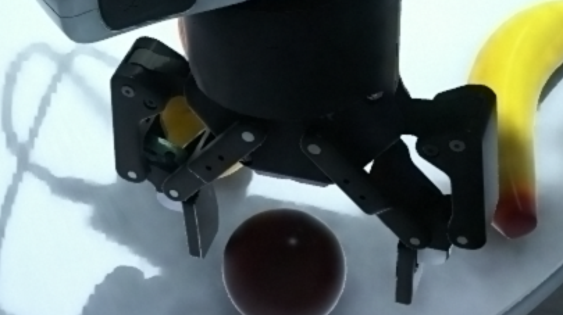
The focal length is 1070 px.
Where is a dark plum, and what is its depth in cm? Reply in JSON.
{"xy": [299, 269], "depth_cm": 43.6}
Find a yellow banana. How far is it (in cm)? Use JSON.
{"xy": [544, 35], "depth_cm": 53.8}
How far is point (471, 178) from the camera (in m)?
0.372
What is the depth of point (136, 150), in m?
0.434
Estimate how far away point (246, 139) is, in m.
0.397
